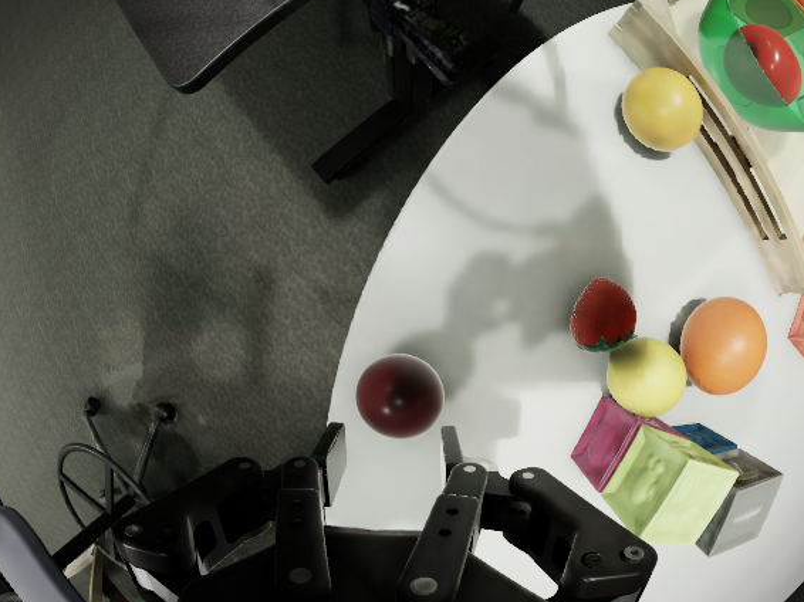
**Quick check: width of the dark red fruit @ (384, 391), in cm? Reply in plain English.**
5.0 cm wide.

**Which of the swivel chair @ (94, 528) and the dark red fruit @ (384, 391) is the camera farther from? Reply in plain English.**
I think the swivel chair.

**Can you tell me which is farther away, the light green cube @ (649, 497) or the orange fruit @ (713, 344)? Reply in plain English.**
Looks like the orange fruit.

